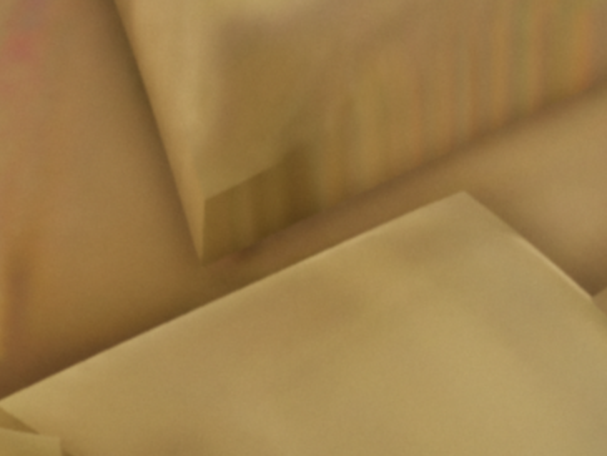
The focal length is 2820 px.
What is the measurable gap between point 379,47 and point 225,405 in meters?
0.062

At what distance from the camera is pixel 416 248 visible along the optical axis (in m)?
0.391

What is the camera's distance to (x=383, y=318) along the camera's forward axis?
38.0cm

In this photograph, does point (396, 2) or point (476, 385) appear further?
point (396, 2)

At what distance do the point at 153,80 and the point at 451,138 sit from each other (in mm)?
45

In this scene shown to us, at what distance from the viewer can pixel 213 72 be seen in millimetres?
406

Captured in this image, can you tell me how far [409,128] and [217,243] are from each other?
33mm

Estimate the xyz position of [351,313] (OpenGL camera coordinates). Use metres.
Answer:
(0.007, -0.012, -0.381)

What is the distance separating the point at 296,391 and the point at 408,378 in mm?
15

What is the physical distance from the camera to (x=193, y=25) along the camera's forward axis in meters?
0.406

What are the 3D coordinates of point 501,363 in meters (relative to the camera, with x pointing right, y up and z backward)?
(0.026, -0.018, -0.375)

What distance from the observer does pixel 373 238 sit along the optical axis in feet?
1.298

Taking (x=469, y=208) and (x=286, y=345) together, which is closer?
(x=286, y=345)

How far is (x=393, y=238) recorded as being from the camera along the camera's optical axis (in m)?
0.394

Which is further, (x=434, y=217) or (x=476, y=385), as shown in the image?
(x=434, y=217)

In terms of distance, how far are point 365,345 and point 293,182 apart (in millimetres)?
40

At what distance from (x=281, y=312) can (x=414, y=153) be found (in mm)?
45

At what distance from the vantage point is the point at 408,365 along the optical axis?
375 millimetres

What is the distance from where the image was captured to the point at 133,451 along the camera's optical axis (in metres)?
0.375

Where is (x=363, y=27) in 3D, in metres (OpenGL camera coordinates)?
(0.009, 0.029, -0.404)

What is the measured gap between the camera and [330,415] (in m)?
0.370
